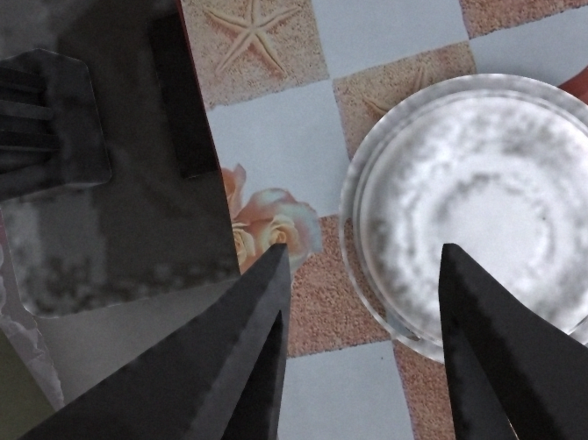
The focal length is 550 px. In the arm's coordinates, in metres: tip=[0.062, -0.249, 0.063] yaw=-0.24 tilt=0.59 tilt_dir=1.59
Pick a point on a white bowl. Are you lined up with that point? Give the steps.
White bowl: at (542, 236)
Going straight down, the gripper lands at: (401, 226)
Error right in the picture ~ 0.052 m
Error up in the picture ~ -0.003 m
Picture right, in the arm's axes = (cos(yaw), sin(yaw)) = (cos(-0.24), sin(-0.24)) = (0.971, -0.238)
Picture up, in the arm's axes = (-sin(yaw), cos(yaw)) = (0.238, 0.971)
Move = error right * picture right + error up * picture up = 0.052 * (0.971, -0.238) + (-0.003) * (0.238, 0.971) = (0.050, -0.015) m
New position = tip + move = (0.062, -0.249) + (0.050, -0.015) = (0.112, -0.264) m
Distance to move = sqrt(0.050**2 + (-0.015)**2) = 0.052 m
Lined up (within 0.02 m)? 0.052 >= 0.02, so no
